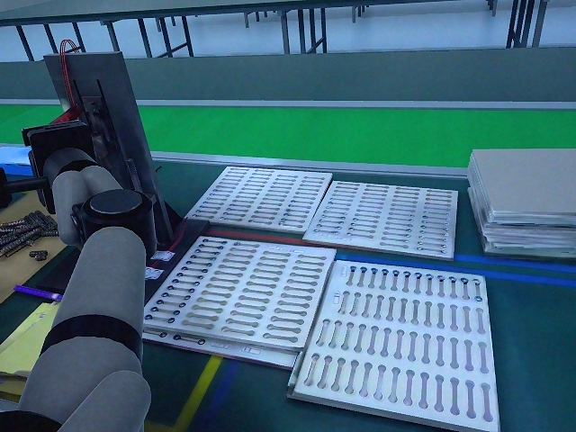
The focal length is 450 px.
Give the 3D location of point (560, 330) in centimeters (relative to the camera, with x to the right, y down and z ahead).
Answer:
(34.2, 14.4, 56.4)

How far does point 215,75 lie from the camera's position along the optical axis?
70.11 inches

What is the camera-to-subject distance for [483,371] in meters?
0.51

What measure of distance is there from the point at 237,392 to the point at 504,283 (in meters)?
0.40

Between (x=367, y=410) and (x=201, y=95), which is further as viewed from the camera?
(x=201, y=95)

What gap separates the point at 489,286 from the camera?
64.1 centimetres

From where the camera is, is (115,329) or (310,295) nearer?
(115,329)

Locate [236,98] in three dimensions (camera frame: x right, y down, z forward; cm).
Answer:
(-17.3, -39.2, 149.8)

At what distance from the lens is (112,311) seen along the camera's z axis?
30.4 centimetres

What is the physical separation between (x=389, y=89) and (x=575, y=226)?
889 millimetres

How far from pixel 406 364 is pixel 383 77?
1.22 metres

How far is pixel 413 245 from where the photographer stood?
72.7 cm

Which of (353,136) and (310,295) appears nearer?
(310,295)

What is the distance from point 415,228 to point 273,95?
873 mm

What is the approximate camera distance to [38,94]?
5.879 ft

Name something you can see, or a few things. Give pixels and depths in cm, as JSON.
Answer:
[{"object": "white tray", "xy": [280, 300], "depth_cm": 63.4}]

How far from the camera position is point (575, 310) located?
58.9 centimetres

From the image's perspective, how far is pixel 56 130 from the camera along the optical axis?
507 millimetres
